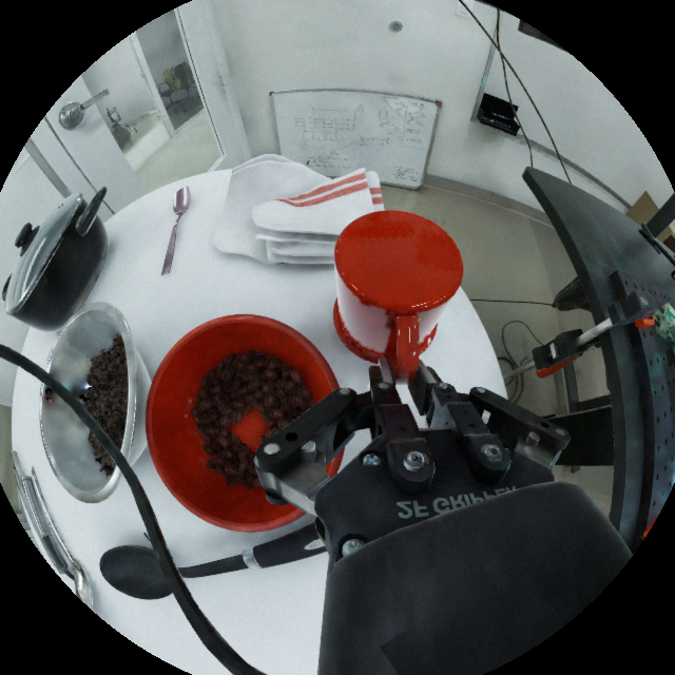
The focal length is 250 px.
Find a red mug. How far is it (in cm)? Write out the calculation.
Position in the image: (392, 250)
Edges: (334, 263), (440, 316)
Size in pixels = sqrt((440 - 334)^2 + (316 - 263)^2) = 119 px
Physical size: about 6.9 cm
Depth = focal length * physical size / size in pixels = 250 * 6.9 / 119 = 14.5 cm
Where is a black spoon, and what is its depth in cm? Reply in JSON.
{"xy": [307, 541], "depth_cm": 15.1}
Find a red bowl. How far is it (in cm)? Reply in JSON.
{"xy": [174, 412], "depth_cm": 18.2}
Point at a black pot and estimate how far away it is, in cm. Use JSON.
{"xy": [83, 272], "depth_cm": 24.0}
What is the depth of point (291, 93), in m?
0.877
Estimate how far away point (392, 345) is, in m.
0.170
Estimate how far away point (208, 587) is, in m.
0.145
